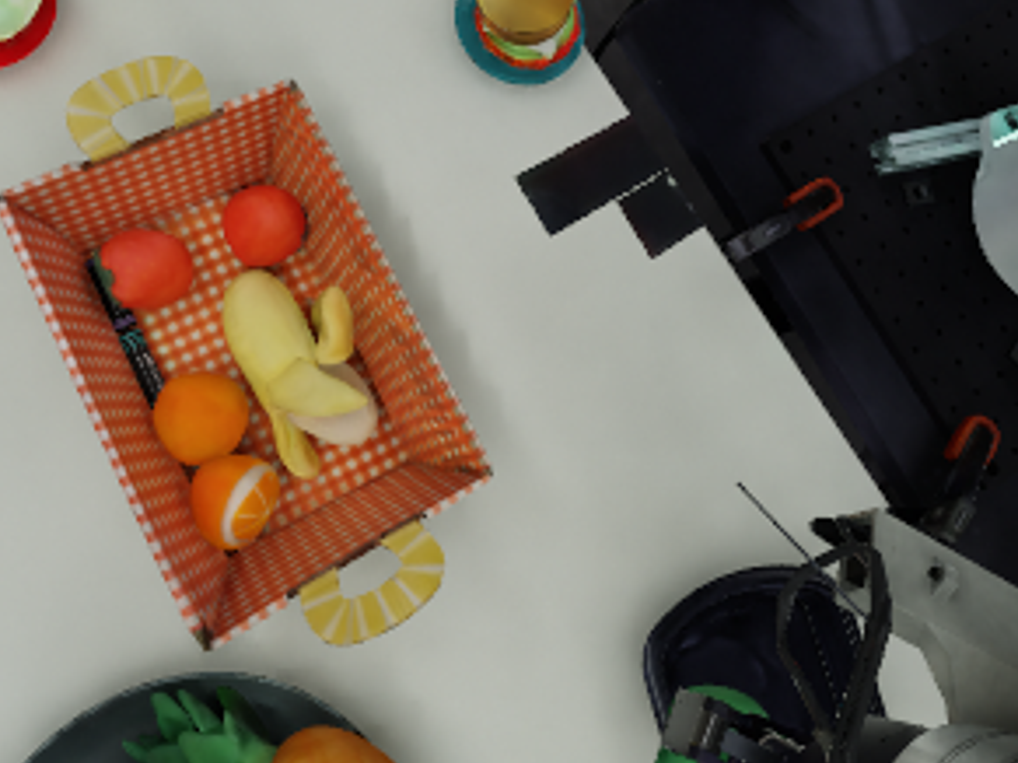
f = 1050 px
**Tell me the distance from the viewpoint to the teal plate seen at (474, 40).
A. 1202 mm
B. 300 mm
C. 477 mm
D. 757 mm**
D

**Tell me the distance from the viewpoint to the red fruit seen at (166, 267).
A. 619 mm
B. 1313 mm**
A

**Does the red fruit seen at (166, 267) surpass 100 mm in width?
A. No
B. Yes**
A

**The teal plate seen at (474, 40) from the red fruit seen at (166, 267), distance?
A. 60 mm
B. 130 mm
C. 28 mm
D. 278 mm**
D

